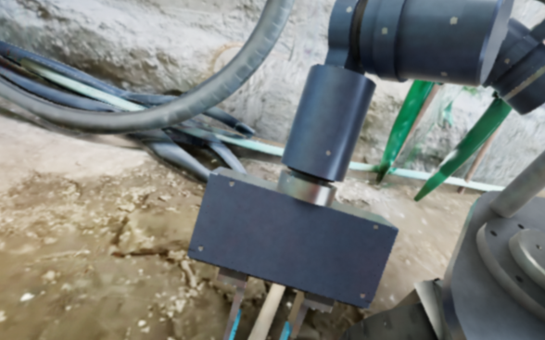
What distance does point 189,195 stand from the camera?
527 mm

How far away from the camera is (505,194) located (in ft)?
0.842

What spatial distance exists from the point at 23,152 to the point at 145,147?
0.190m

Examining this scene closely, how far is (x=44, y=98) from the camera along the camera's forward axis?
1.788 ft

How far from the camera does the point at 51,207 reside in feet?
1.458

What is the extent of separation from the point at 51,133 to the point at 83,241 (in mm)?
263

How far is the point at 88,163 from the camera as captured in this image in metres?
0.526

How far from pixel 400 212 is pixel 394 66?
0.505 metres

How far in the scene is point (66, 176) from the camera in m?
0.493

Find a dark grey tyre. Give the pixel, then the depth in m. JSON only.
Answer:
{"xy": [230, 71], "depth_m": 0.497}

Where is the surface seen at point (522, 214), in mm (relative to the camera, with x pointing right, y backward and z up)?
(234, -273, -42)

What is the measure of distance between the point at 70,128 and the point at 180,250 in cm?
31.3

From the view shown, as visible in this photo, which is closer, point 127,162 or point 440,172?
point 127,162

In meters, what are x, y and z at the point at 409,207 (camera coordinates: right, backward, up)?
(0.310, -0.664, -0.084)

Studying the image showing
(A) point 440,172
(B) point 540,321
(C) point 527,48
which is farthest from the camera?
(A) point 440,172

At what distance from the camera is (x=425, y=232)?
614 mm

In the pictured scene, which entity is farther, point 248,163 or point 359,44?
point 248,163

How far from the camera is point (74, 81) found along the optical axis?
59.6 cm
